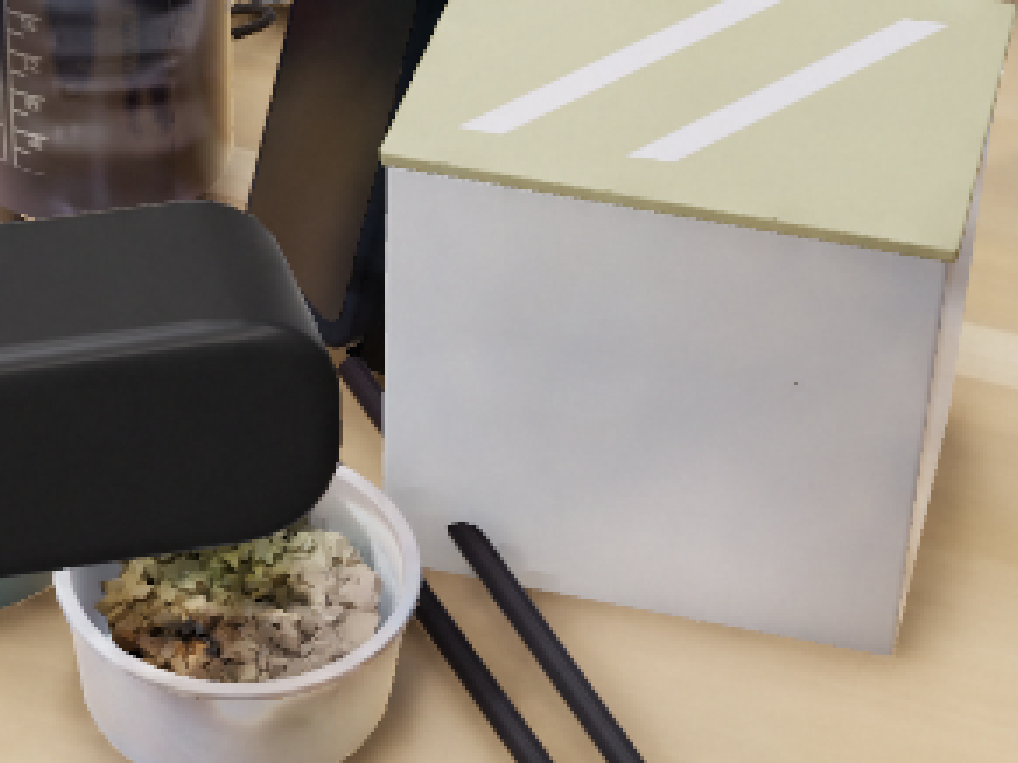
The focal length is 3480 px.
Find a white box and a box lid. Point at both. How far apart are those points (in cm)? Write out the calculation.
White box: pixel (701, 365), depth ~ 95.3 cm
Box lid: pixel (900, 120), depth ~ 94.9 cm
Difference in the image plane ~ 8.6 cm
Depth difference = 95.3 - 94.9 = 0.4 cm
Distance = sqrt(difference in the image plane**2 + depth difference**2) = sqrt(8.6**2 + 0.4**2) = 8.6 cm
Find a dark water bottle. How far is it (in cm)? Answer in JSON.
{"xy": [64, 8], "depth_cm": 108.7}
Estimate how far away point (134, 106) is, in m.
1.11
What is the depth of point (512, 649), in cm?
100.1
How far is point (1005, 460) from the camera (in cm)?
106.7
